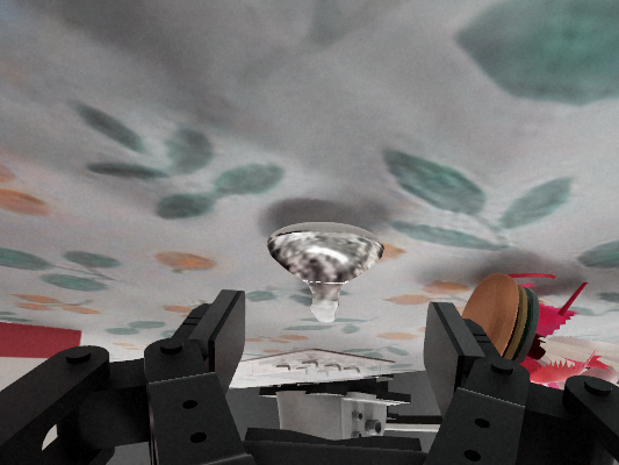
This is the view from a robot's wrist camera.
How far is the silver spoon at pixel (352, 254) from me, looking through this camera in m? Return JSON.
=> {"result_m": 0.179}
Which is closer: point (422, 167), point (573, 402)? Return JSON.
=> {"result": "point (573, 402)"}
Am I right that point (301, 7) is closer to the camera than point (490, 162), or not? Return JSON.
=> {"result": true}
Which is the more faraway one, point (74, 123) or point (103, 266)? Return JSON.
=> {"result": "point (103, 266)"}
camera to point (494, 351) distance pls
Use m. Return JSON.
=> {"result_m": 0.125}
